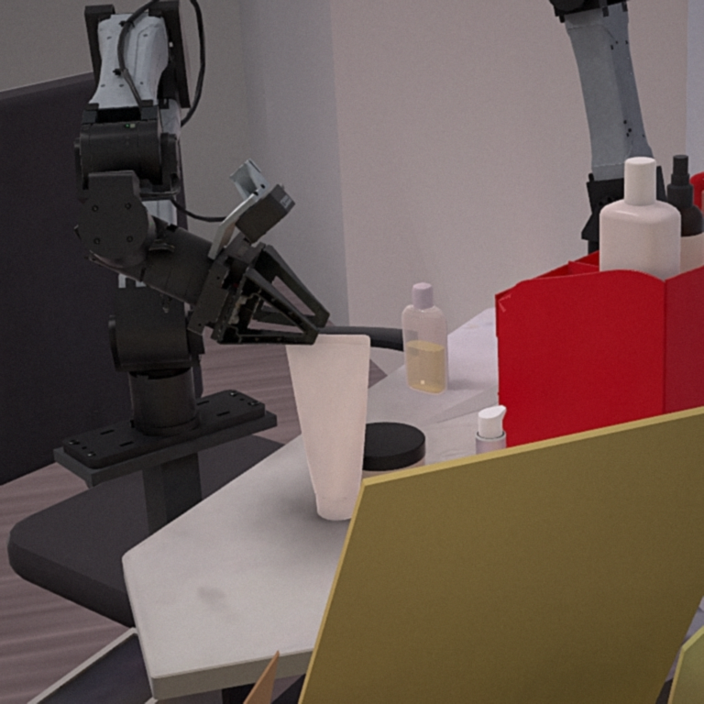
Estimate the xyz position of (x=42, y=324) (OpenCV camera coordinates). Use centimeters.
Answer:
(-41.5, -3.6, 211.9)

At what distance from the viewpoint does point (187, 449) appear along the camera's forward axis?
1.54m

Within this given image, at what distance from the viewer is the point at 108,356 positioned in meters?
2.22

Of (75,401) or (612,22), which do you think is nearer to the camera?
(612,22)

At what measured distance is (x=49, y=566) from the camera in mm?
2004

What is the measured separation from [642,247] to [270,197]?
0.30 meters

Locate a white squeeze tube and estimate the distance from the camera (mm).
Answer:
[346, 364], 1353 mm

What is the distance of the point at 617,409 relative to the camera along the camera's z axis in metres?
1.34

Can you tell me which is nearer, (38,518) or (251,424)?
(251,424)

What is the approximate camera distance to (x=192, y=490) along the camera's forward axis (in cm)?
158.5

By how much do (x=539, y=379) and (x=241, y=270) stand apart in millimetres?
283

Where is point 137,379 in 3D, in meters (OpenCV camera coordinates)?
(-0.207, 0.027, 1.529)

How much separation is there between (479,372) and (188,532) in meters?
0.45

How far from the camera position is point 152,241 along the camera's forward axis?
129.8cm

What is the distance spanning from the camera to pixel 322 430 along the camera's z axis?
136.7 centimetres

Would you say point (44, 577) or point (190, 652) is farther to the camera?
point (44, 577)

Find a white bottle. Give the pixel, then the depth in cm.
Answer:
(659, 239), 127.8 cm

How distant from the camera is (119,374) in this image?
7.345ft

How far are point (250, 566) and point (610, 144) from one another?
752mm
